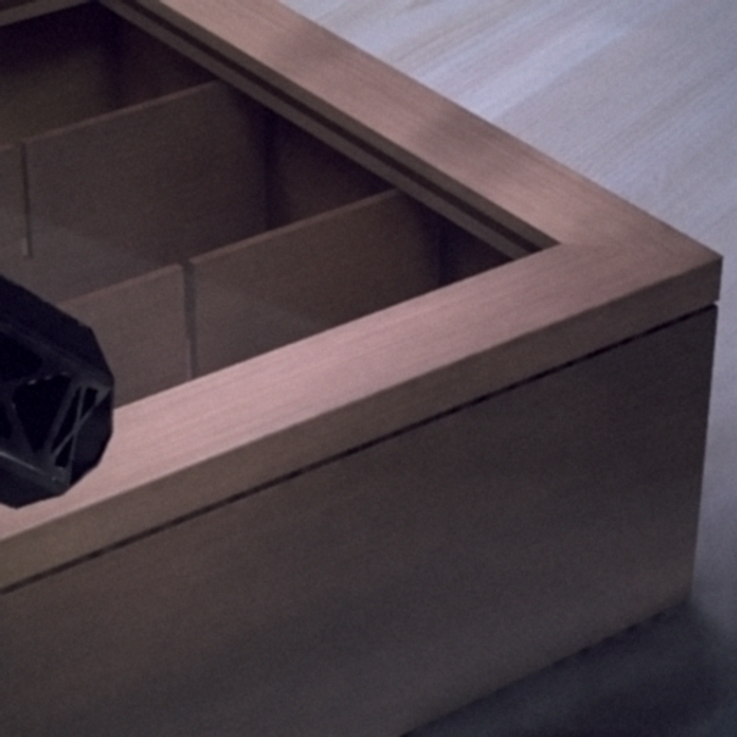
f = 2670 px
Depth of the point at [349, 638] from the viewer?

~52.5 centimetres

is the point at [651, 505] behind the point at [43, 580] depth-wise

yep

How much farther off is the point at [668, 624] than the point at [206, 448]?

~9.9 centimetres

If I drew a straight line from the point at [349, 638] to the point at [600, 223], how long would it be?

~10.3 centimetres

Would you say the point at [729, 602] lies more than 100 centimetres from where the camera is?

nope

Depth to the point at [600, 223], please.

~55.6 centimetres

